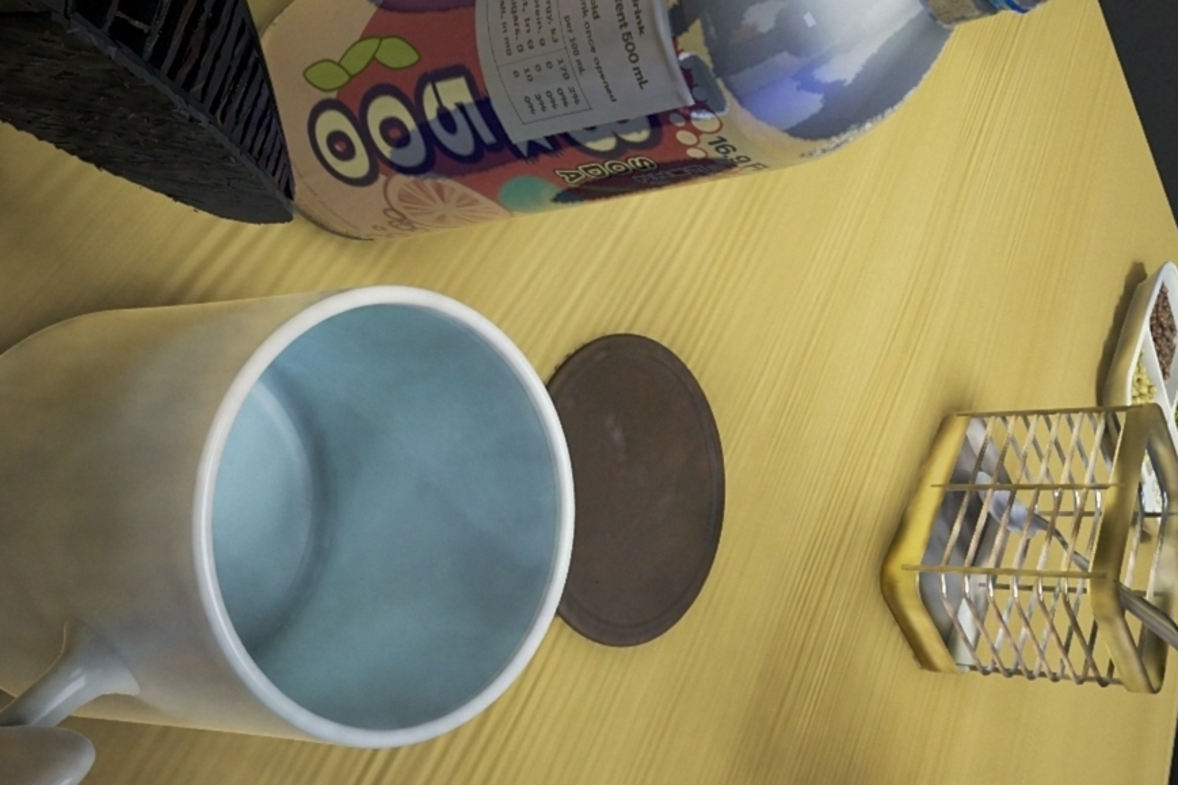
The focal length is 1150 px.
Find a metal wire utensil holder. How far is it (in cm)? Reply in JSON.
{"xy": [944, 590], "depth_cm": 48.5}
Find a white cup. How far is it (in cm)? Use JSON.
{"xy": [290, 491], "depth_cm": 27.1}
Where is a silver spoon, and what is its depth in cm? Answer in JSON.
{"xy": [1166, 629], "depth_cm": 41.5}
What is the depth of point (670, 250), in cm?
40.2
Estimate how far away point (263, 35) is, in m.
0.275
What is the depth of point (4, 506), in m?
0.195
